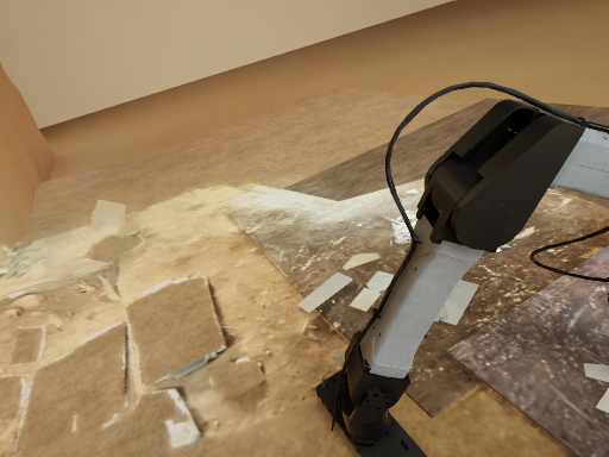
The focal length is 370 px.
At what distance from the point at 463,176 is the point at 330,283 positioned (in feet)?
1.786

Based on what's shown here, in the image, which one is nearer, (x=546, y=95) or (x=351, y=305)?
(x=351, y=305)

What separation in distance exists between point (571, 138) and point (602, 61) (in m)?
2.111

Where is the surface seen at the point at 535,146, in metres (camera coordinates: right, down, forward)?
(0.182, -0.064, 0.293)

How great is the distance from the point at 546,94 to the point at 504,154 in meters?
1.643

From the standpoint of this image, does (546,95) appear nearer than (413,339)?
No

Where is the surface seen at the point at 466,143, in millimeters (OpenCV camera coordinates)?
(159, -83, 365)

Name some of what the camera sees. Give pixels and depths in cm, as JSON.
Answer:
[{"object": "offcut", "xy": [591, 369], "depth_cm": 54.5}, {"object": "grey rectangular plate", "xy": [325, 293], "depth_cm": 82.8}]

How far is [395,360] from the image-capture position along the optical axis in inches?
17.21

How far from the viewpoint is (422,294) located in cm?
39.5

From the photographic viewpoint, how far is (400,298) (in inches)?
15.96

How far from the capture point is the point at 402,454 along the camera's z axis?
0.496 metres

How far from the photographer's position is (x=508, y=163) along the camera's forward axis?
0.303 metres

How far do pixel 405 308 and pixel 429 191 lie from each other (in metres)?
0.129

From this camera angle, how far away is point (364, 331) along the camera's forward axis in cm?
45.2

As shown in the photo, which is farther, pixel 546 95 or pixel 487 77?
pixel 487 77

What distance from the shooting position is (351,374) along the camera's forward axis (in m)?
0.473

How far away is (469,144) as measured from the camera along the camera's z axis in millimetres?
361
